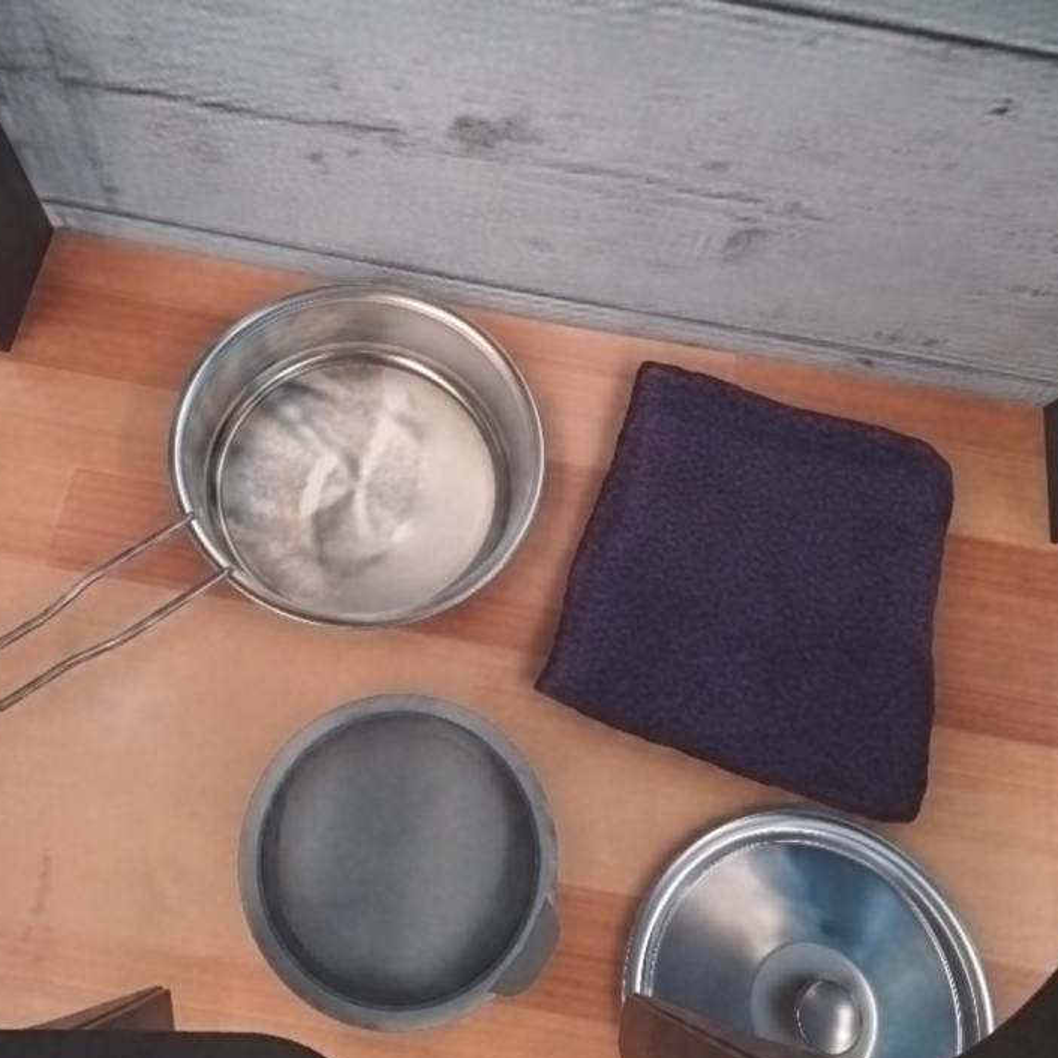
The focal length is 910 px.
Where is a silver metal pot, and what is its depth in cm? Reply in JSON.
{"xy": [327, 520], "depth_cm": 26.2}
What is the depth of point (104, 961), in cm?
22.2
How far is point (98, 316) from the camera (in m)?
0.278
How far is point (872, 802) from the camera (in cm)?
23.7
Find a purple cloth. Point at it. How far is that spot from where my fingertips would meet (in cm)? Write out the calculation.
Where the fingertips would meet: pixel (398, 1012), depth ≈ 14.9 cm
Purple cloth: pixel (718, 652), depth ≈ 24.8 cm
Forward = object depth - fingertip depth = 24.8 - 14.9 = 9.9 cm
Right of the fingertips ≈ 8.4 cm
Down from the fingertips ≈ -4.7 cm
Distance = √(forward² + right² + down²) = √(9.9² + 8.4² + (-4.7)²) = 13.8 cm
